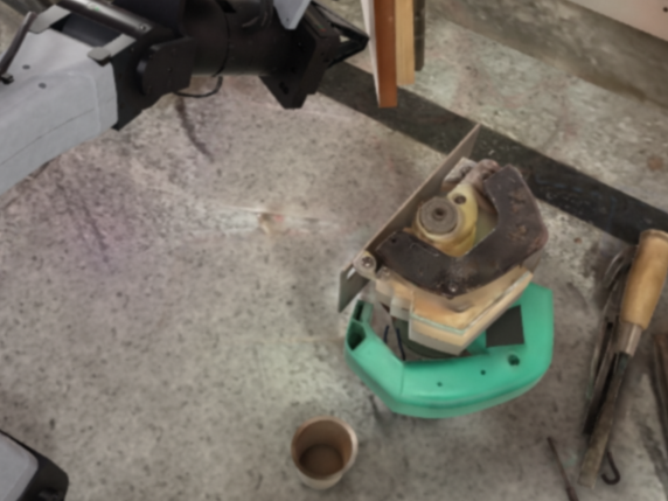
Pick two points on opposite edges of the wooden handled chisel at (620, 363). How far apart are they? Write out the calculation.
Actual span ≈ 24.6 cm
Edges: (585, 486), (660, 230)
Apparent span = √((660 - 585)² + (486 - 230)²) = 267 px
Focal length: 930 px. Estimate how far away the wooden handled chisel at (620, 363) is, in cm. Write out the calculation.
Depth = focal length · actual span / apparent span = 930 · 24.6 / 267 = 85.7 cm
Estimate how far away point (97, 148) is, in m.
1.019
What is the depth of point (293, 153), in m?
1.007
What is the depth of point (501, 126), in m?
1.017
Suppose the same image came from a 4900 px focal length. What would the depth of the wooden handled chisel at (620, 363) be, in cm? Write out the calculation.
Depth = focal length · actual span / apparent span = 4900 · 24.6 / 267 = 451.5 cm
